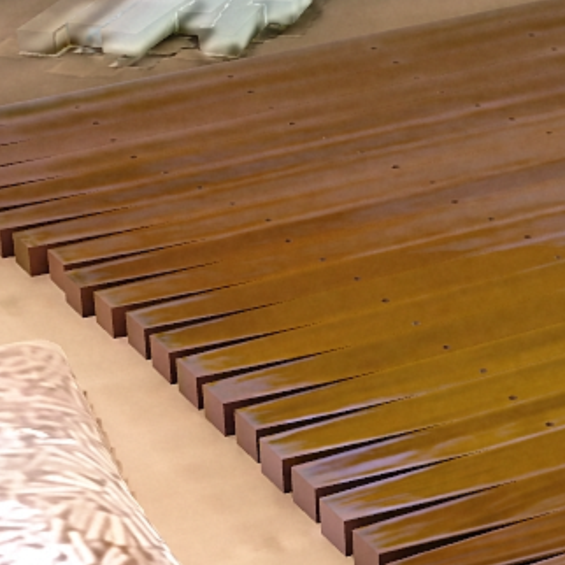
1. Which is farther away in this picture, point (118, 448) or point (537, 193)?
point (537, 193)
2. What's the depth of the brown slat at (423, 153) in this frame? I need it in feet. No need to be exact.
6
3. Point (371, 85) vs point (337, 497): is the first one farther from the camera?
yep
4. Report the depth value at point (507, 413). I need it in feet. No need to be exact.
4
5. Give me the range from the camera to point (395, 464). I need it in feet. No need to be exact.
4
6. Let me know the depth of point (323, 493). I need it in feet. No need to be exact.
4
